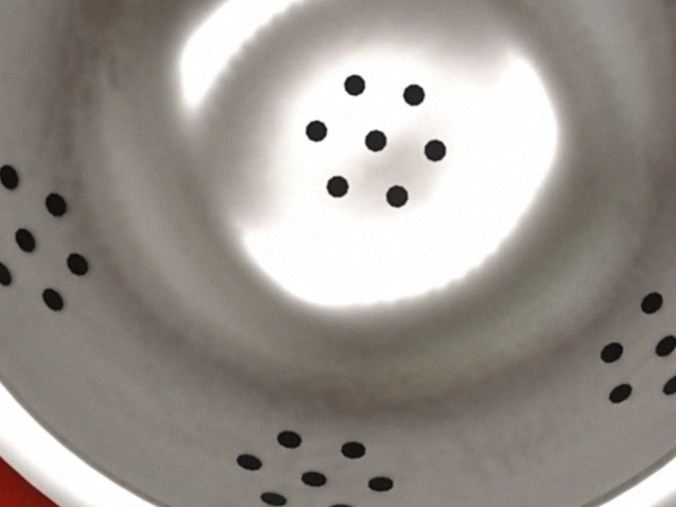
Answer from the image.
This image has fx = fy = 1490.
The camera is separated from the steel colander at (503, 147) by 17 centimeters.
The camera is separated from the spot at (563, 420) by 16 centimeters.
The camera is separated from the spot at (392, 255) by 17 centimeters.
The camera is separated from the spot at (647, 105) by 17 centimeters.
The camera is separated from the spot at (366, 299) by 17 centimeters.
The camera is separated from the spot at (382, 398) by 16 centimeters.
